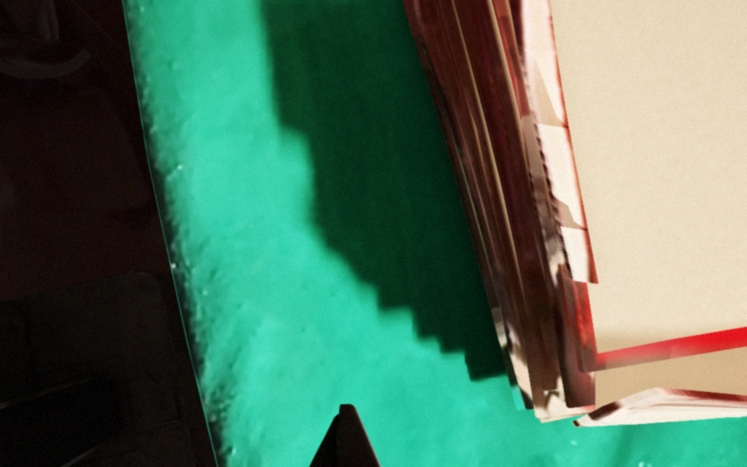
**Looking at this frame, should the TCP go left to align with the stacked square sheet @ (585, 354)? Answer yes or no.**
no

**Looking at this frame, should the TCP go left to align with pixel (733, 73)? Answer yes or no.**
no

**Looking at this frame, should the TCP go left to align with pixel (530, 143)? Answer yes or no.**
no

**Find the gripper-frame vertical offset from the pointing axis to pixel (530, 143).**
53 mm up

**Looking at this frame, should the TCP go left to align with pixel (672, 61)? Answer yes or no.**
no

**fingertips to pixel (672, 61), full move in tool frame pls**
100 mm right, 76 mm up, 67 mm forward

